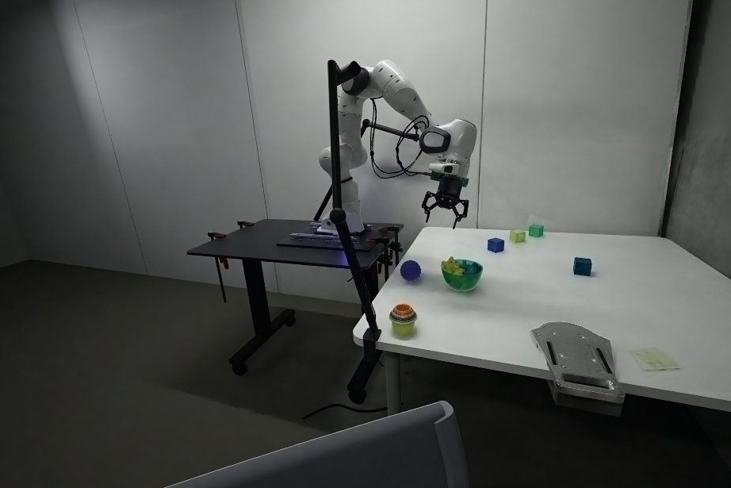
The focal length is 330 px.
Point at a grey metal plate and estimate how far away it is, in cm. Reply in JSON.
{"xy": [576, 377], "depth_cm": 76.5}
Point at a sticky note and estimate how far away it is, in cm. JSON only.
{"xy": [645, 363], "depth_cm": 81.1}
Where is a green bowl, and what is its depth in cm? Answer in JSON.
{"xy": [468, 282], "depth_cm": 117.5}
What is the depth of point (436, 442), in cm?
31.8
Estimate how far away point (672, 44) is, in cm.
143.7
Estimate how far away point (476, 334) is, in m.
0.97
